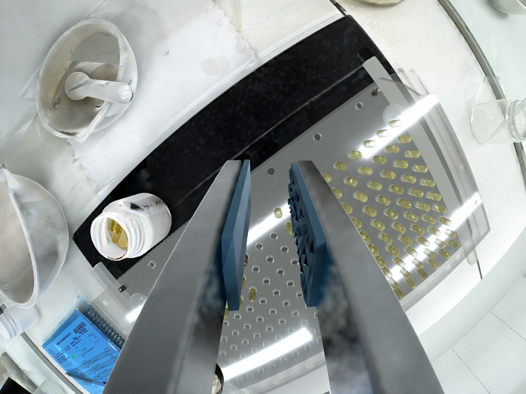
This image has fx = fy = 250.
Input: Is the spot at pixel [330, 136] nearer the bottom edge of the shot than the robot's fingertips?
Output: no
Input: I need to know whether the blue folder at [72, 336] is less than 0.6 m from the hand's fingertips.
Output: yes
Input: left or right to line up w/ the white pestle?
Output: left
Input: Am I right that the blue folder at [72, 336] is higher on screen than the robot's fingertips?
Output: no
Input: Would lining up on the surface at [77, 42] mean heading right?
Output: no
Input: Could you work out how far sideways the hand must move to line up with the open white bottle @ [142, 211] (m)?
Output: 0.102 m to the left
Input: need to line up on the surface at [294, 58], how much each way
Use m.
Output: 0.025 m to the right; 0.068 m up
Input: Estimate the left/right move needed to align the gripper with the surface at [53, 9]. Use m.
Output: 0.208 m to the left
